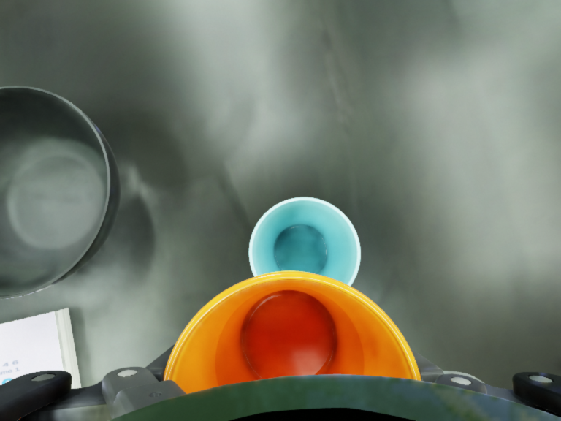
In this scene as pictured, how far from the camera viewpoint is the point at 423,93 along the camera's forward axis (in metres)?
0.334

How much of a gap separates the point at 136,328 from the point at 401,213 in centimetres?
27.1

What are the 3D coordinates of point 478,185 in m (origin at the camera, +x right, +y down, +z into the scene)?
(0.188, -0.024, 0.323)

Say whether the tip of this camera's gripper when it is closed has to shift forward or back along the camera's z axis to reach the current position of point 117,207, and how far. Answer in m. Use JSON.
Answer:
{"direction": "forward", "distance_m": 0.140}

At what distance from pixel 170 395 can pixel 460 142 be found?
1.119 ft

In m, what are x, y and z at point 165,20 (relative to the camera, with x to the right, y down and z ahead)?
(-0.118, -0.195, 0.349)

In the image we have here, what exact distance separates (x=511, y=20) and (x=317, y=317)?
1.187ft

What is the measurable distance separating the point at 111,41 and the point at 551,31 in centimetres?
44.3

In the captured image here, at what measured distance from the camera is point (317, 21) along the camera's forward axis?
1.131 feet

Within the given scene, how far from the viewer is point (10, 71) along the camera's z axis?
34.8 centimetres

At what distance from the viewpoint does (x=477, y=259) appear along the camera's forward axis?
1.037 feet

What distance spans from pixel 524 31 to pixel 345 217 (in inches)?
11.26

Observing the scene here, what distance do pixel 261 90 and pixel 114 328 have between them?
26.8 centimetres

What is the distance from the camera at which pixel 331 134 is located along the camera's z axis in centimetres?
33.2

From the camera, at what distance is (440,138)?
32.9 cm

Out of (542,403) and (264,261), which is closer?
(542,403)

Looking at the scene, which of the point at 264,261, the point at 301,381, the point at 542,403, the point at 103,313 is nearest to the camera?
the point at 301,381

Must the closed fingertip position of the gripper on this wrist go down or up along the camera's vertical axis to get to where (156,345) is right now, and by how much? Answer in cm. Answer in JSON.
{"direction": "down", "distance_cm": 6.1}

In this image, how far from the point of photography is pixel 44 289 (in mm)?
323

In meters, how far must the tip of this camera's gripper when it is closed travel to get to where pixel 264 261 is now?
0.131

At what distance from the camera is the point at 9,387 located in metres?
0.080

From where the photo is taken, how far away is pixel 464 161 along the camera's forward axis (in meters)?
0.326

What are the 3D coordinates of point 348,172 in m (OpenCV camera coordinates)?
(0.066, -0.036, 0.328)

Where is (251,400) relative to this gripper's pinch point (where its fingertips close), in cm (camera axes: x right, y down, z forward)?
(-0.5, -5.4, -12.7)

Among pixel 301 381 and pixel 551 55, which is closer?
pixel 301 381

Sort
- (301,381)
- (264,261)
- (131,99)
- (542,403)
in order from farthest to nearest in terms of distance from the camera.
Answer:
(131,99) → (264,261) → (542,403) → (301,381)

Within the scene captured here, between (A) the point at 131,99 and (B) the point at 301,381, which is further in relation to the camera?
(A) the point at 131,99
